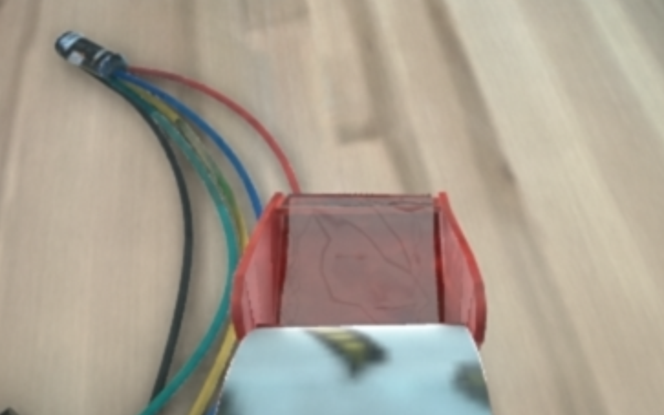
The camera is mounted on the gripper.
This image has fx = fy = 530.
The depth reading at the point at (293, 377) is 10 centimeters.
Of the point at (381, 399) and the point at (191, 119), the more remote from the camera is the point at (191, 119).
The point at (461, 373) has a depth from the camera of 10 centimeters.
